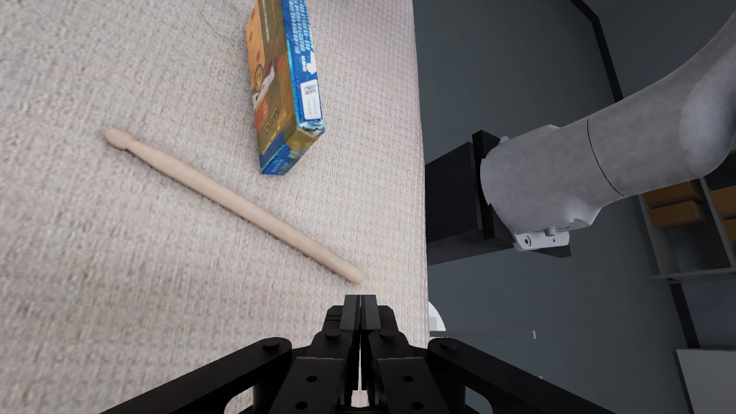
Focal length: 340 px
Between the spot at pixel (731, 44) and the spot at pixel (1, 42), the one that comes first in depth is the spot at pixel (1, 42).
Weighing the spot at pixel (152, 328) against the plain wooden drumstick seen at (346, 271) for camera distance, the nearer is the spot at pixel (152, 328).
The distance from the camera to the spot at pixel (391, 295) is 14.0 inches.
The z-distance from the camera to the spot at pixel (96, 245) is 9.0 inches.
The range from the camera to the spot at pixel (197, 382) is 3.3 inches.
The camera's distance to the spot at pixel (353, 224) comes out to 13.9 inches.
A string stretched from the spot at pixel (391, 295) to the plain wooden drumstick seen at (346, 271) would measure 2.7 inches.
